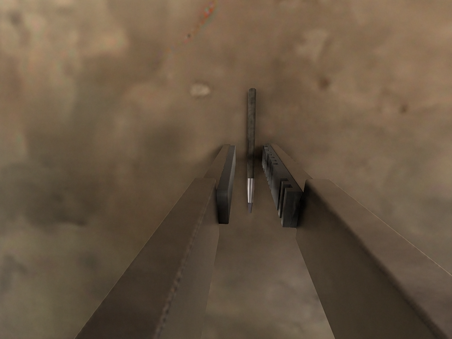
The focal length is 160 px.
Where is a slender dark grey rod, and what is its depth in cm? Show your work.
Pixel: (250, 167)
Edges: (249, 213), (252, 87)
Size in pixels = sqrt((252 - 249)^2 + (213 - 87)^2) = 126 px
True size: about 7.4 cm
Depth = focal length * true size / size in pixels = 160 * 7.4 / 126 = 9.4 cm
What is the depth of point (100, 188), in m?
0.110
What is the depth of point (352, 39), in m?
0.087
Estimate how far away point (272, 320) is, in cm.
10.4
